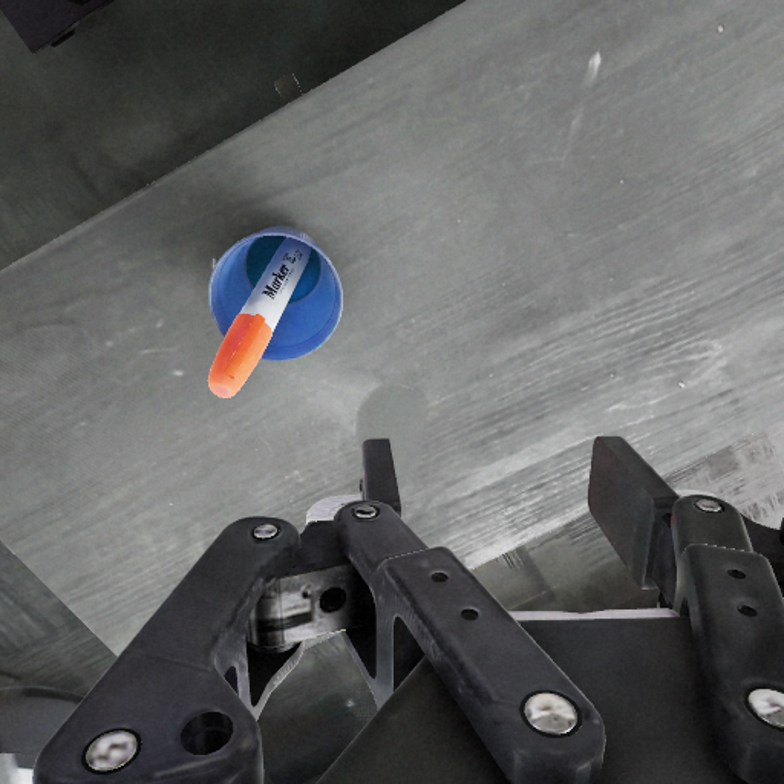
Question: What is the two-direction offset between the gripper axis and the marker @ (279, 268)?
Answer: 8.5 cm to the left, then 1.9 cm up.

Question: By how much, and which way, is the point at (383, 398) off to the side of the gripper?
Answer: 2.0 cm to the left.

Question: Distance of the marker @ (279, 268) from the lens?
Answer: Approx. 39.4 cm.

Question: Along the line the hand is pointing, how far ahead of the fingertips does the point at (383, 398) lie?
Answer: Approx. 30.2 cm.

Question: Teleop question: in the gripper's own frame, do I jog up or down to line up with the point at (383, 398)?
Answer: Down.

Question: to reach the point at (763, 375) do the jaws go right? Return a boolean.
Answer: True

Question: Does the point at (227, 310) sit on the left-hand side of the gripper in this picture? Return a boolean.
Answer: True

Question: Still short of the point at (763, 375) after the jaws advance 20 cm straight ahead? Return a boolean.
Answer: True

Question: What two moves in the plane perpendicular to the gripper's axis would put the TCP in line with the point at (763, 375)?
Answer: 28.2 cm to the right, then 7.8 cm down.

